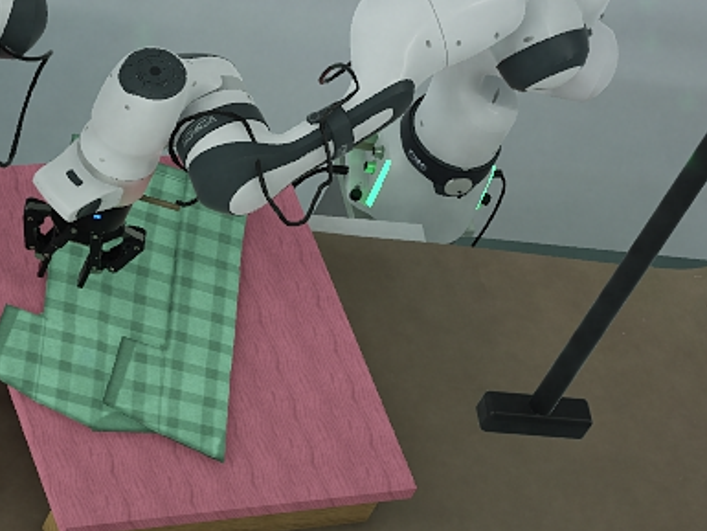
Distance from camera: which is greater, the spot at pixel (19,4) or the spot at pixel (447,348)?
Probably the spot at pixel (447,348).
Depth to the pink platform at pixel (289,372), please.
Its depth is about 14.8 feet.
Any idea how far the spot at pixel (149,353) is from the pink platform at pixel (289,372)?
About 0.6 feet apart.
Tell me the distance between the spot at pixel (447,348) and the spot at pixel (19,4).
roughly 2.9 feet
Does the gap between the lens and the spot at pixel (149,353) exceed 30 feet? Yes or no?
no
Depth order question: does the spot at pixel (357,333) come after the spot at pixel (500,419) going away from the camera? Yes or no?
yes
